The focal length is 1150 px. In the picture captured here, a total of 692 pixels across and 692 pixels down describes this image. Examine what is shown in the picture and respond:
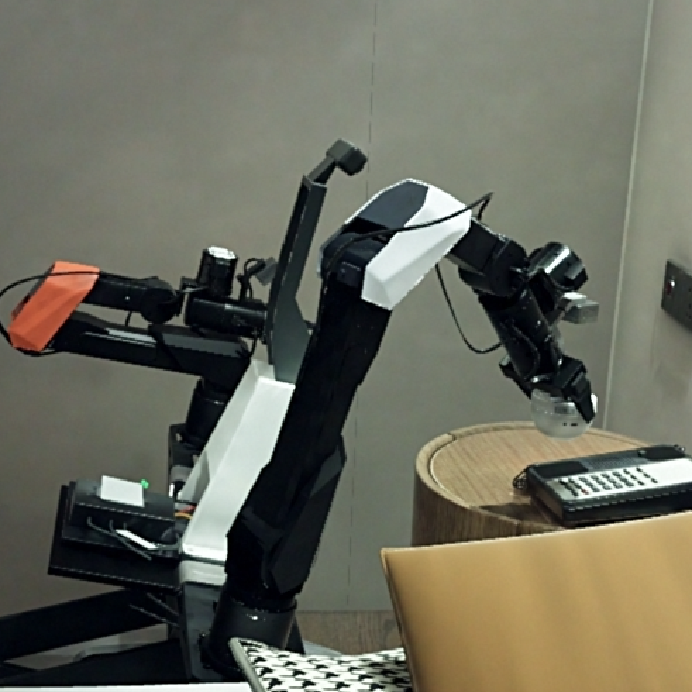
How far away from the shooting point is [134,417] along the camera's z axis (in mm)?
2227

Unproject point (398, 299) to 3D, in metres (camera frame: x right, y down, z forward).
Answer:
(0.051, -0.046, 1.132)

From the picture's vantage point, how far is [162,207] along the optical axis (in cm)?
212.1

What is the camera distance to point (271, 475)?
1.171 metres

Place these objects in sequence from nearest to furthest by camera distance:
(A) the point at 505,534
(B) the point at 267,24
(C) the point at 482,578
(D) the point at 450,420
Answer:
(C) the point at 482,578
(A) the point at 505,534
(B) the point at 267,24
(D) the point at 450,420

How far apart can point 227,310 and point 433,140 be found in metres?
0.593

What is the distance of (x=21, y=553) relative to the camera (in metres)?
2.282

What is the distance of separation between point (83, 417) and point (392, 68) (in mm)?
882

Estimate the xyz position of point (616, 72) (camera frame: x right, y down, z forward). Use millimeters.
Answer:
(502, -507, 2131)

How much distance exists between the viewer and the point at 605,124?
7.072ft

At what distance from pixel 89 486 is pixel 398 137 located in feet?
3.131

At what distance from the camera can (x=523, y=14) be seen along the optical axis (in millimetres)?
2086

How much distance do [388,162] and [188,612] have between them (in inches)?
42.97

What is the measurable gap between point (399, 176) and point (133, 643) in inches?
37.95

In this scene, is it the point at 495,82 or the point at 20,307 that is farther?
the point at 495,82

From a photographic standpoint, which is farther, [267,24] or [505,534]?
[267,24]

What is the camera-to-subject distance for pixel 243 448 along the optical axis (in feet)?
4.745

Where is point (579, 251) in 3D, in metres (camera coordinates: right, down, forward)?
(0.452, -0.183, 2.219)

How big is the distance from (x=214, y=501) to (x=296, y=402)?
0.340m

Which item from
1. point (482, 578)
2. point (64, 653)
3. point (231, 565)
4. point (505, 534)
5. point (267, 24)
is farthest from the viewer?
point (267, 24)

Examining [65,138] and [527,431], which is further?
[65,138]

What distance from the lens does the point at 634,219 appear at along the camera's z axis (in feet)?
7.141

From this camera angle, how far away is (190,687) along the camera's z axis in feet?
3.579
